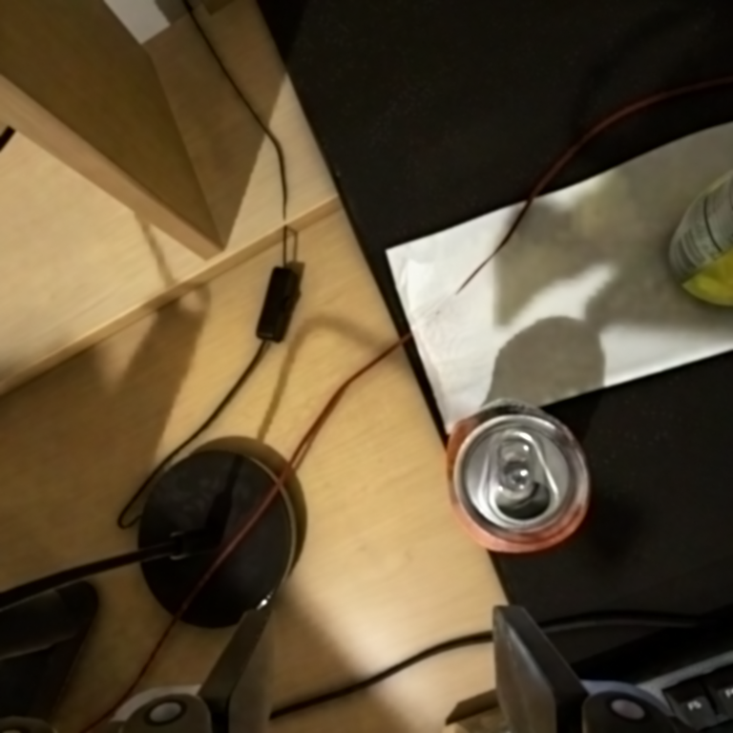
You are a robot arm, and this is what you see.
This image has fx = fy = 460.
Does the red cable @ x=148, y=663 lie closer than 400 millimetres to the tips of the claw? Return a boolean. True
Relative to the gripper, how far over to the left or right is the black cable @ x=346, y=691 in millimeters? 17 millimetres to the left
What is the projected distance from the fingertips to the orange soda can @ x=519, y=492 along the approach direction in millimeters? Roughly 82 millimetres
In the image from the wrist camera, what shift lines the gripper up on the black lamp cord @ x=229, y=395 in millimeters? 111 millimetres to the left / 70 millimetres up
Which is nearer the fingertip pads, the spot at pixel x=405, y=410 or the lamp cord switch @ x=271, y=333? The spot at pixel x=405, y=410
Would the hand remain short of the black lamp @ x=223, y=483 following a 500 millimetres forward move along its axis? Return a boolean. False
Estimate how much forward motion is left before the fingertips draw even with the spot at pixel x=456, y=481. Measure in millimeters. Roughly 85 millimetres
